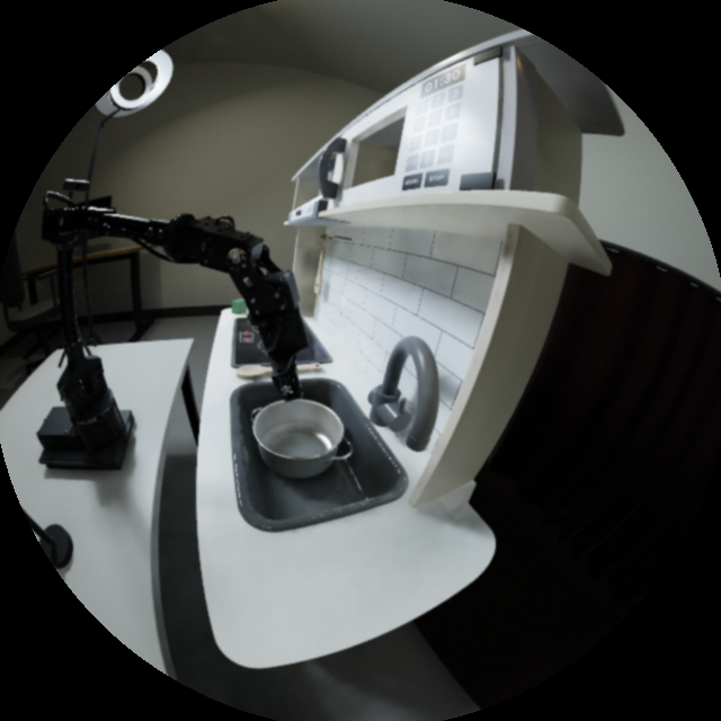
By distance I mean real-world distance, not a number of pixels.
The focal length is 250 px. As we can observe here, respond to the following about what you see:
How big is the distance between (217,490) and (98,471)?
30.9 cm

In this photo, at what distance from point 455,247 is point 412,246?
0.079m

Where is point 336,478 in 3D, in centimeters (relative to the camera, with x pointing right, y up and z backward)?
(-3.2, -15.6, -31.3)

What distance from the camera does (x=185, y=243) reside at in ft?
0.591

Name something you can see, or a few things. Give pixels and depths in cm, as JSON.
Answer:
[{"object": "microwave door", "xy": [377, 163], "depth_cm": 21.3}, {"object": "pot", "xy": [306, 451], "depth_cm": 34.7}, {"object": "tap spout", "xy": [390, 384], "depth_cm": 31.2}]

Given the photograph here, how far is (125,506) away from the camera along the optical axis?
0.213 meters

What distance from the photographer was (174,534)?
496 mm

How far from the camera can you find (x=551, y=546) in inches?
23.07

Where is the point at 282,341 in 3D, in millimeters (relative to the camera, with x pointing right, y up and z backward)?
(-81, 19, -253)

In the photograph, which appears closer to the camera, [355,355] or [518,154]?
[518,154]

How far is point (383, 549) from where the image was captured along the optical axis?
178 millimetres

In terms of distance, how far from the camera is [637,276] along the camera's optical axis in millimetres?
407

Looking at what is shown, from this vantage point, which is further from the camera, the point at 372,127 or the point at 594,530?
the point at 594,530

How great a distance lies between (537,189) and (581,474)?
3.209 ft

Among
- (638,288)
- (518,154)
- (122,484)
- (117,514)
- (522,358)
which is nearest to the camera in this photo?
(518,154)

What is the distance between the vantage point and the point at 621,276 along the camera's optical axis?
470 mm

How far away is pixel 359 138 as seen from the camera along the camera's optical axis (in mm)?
230

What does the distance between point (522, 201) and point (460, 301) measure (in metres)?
0.166
